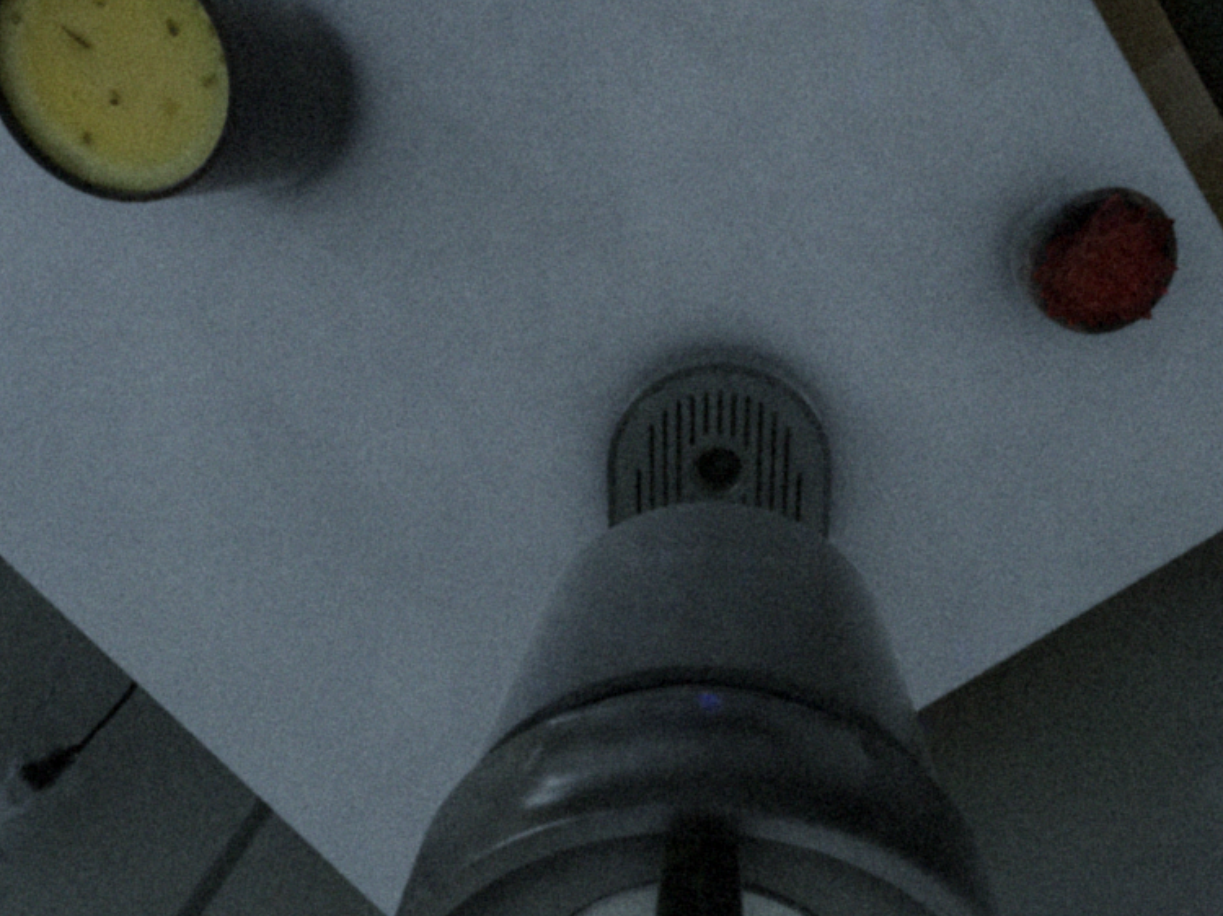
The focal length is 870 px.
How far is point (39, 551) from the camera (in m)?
0.47
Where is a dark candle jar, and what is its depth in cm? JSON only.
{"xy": [253, 85], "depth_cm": 31.2}
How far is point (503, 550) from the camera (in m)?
0.46
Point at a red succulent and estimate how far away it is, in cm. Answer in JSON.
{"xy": [1062, 273], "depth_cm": 35.7}
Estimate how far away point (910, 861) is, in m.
0.13
